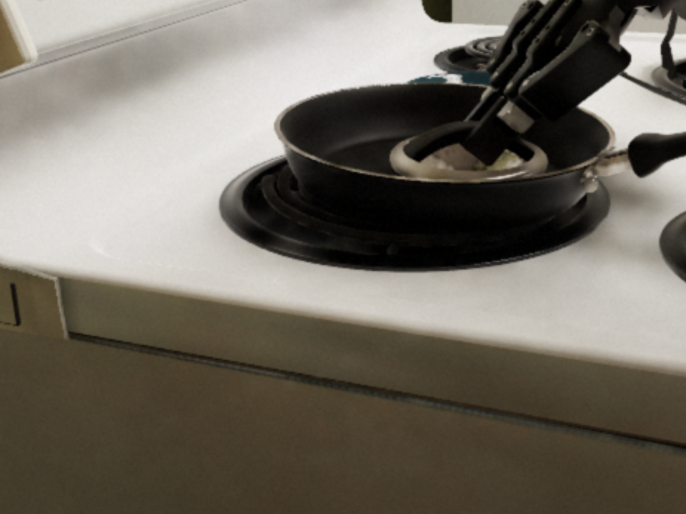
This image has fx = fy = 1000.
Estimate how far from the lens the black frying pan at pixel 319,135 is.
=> 66.4 centimetres
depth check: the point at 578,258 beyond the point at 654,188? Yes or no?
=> No
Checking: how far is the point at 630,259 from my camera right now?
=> 53.1 centimetres
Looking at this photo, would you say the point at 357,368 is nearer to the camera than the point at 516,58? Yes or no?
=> Yes
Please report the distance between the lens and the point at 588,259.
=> 53.3 centimetres
